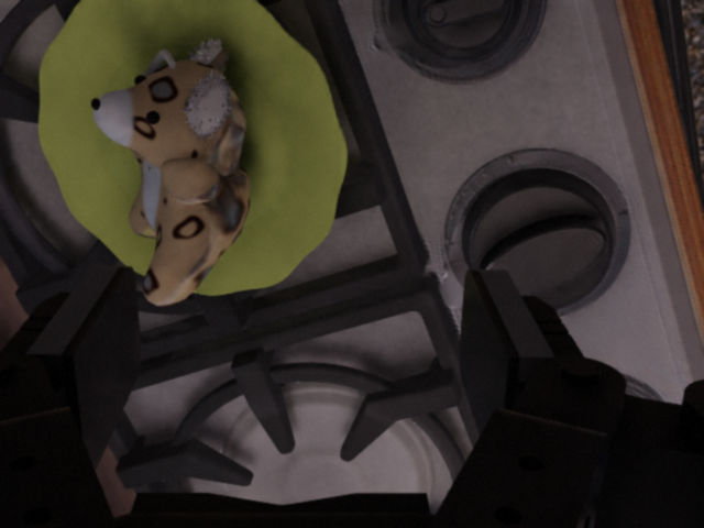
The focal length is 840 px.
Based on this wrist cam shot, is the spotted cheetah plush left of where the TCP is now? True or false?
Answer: true
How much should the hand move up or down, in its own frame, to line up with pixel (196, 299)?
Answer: The TCP, moving up or down in the end effector's frame to center on pixel (196, 299), needs to go 0.045 m down.
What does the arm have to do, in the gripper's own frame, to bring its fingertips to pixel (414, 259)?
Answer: The hand-frame displacement from the fingertips to pixel (414, 259) is 0.032 m to the right, 0.031 m down and 0.112 m forward.
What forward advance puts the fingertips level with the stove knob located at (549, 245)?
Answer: Roughly 0.095 m.
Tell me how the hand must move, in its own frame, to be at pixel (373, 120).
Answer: The hand-frame displacement from the fingertips to pixel (373, 120) is 0.019 m to the right, 0.013 m up and 0.116 m forward.
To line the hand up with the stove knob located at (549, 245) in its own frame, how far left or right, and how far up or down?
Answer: The gripper should go 0.071 m to the right and 0.021 m down.
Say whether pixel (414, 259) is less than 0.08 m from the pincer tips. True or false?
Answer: false
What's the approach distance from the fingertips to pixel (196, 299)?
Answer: Around 0.114 m to go.
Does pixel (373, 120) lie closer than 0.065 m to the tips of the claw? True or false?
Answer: false
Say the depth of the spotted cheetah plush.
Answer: It's about 0.208 m away.
